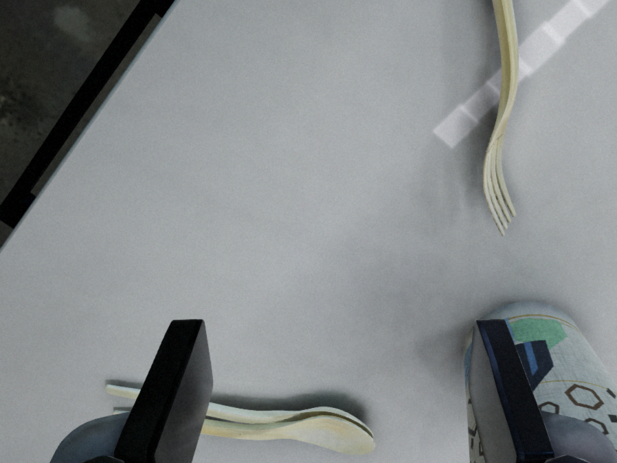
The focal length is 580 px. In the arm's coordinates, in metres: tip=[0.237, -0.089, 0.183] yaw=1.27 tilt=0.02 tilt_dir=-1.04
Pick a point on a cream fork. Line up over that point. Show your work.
Cream fork: pixel (508, 65)
Going straight down, the gripper lands at: (349, 139)
Offset right in the image ~ 0.057 m
Offset up in the image ~ 0.038 m
Image right, in the arm's axes = (cos(yaw), sin(yaw)) = (cos(1.27), sin(1.27)) = (0.296, 0.955)
Image up, in the arm's axes = (-sin(yaw), cos(yaw)) = (-0.955, 0.296)
Move = offset right * image right + offset up * image up = 0.057 * (0.296, 0.955) + 0.038 * (-0.955, 0.296) = (-0.019, 0.066) m
Target = tip + move = (0.237, -0.089) + (-0.019, 0.066) = (0.218, -0.023) m
Length of the move = sqrt((-0.019)**2 + 0.066**2) = 0.069 m
Lined up already (within 0.02 m)? 0.069 >= 0.02, so no
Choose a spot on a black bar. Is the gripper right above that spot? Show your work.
Black bar: pixel (122, 42)
Going straight down, the gripper lands at: (349, 139)
Offset right in the image ~ -0.136 m
Offset up in the image ~ 0.012 m
Image right, in the arm's axes = (cos(yaw), sin(yaw)) = (cos(1.27), sin(1.27)) = (0.296, 0.955)
Image up, in the arm's axes = (-sin(yaw), cos(yaw)) = (-0.955, 0.296)
Move = offset right * image right + offset up * image up = -0.136 * (0.296, 0.955) + 0.012 * (-0.955, 0.296) = (-0.052, -0.126) m
Target = tip + move = (0.237, -0.089) + (-0.052, -0.126) = (0.185, -0.215) m
Length of the move = sqrt((-0.052)**2 + (-0.126)**2) = 0.136 m
Lined up (within 0.02 m)? 0.136 >= 0.02, so no
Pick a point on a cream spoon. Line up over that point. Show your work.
Cream spoon: pixel (330, 438)
Going straight down, the gripper lands at: (349, 139)
Offset right in the image ~ -0.012 m
Offset up in the image ~ -0.181 m
Image right, in the arm's axes = (cos(yaw), sin(yaw)) = (cos(1.27), sin(1.27)) = (0.296, 0.955)
Image up, in the arm's axes = (-sin(yaw), cos(yaw)) = (-0.955, 0.296)
Move = offset right * image right + offset up * image up = -0.012 * (0.296, 0.955) + (-0.181) * (-0.955, 0.296) = (0.169, -0.065) m
Target = tip + move = (0.237, -0.089) + (0.169, -0.065) = (0.406, -0.154) m
Length of the move = sqrt(0.169**2 + (-0.065)**2) = 0.181 m
Lined up already (within 0.02 m)? 0.181 >= 0.02, so no
